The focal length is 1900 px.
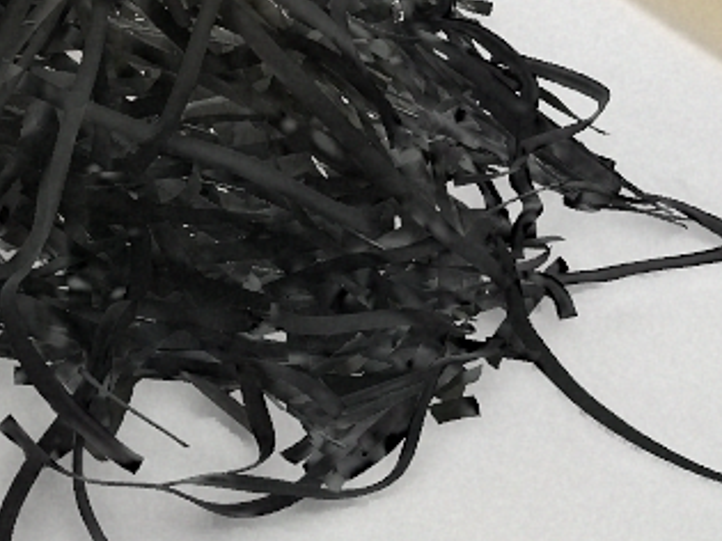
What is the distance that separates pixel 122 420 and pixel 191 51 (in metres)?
0.15

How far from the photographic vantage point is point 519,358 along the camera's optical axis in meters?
0.74

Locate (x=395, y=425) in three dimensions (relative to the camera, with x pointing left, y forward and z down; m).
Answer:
(-0.012, 0.675, 0.054)

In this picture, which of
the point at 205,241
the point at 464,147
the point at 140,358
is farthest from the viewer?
the point at 464,147

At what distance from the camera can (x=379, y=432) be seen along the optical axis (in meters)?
0.67

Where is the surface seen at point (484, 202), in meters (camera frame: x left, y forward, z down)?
(-0.052, 0.806, -0.029)

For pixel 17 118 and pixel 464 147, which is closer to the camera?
pixel 17 118

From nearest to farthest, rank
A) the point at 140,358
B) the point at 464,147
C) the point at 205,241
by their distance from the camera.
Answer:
the point at 140,358 < the point at 205,241 < the point at 464,147

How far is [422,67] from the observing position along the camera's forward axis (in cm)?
80.8

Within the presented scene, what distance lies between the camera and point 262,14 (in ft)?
2.68

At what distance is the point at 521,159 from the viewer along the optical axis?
776mm

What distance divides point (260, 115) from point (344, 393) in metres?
0.14

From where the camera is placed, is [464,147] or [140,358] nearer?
[140,358]

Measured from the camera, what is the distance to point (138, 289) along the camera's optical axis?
66.5 centimetres

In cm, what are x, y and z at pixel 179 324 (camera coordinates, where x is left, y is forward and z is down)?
(6.4, 66.8, 1.9)

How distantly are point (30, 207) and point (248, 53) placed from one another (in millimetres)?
118

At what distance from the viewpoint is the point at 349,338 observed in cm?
69.6

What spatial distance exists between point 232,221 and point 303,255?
0.04 metres

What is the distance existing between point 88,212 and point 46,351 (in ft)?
0.23

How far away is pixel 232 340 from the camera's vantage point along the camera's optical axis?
66.7cm

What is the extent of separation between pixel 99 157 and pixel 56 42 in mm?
88

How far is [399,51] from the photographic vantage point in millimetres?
839
